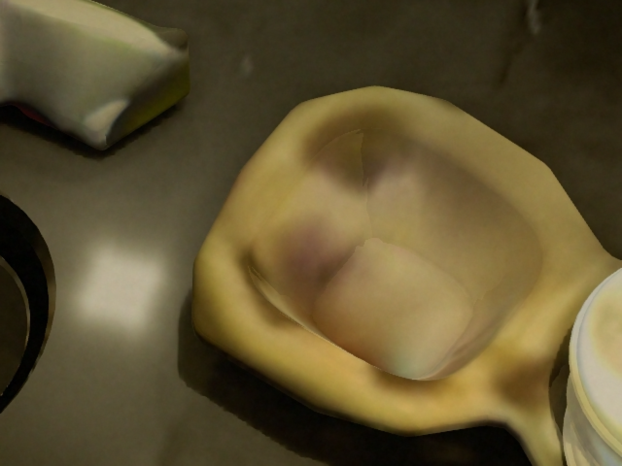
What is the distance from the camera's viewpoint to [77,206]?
0.625 metres

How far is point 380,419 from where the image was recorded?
537 mm

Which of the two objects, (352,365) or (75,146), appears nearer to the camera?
(352,365)

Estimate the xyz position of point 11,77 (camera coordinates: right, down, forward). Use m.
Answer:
(-0.098, -0.051, 0.616)

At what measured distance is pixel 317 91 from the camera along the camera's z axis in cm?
65.2

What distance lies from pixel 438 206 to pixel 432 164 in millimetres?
14

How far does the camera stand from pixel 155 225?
2.037 ft

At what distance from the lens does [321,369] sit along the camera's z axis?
0.546 m

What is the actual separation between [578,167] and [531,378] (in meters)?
0.114

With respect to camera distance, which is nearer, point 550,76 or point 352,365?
point 352,365

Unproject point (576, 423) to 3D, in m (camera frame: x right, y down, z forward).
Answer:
(0.074, 0.053, 0.525)

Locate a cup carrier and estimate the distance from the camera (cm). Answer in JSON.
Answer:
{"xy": [449, 226], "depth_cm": 59.9}

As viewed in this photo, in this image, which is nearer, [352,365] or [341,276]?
[352,365]

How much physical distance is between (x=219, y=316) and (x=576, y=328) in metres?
0.106

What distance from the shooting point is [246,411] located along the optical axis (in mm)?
584

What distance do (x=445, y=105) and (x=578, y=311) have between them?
3.31 inches

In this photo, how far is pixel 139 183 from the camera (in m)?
0.630

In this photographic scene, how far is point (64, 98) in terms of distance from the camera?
0.613 metres
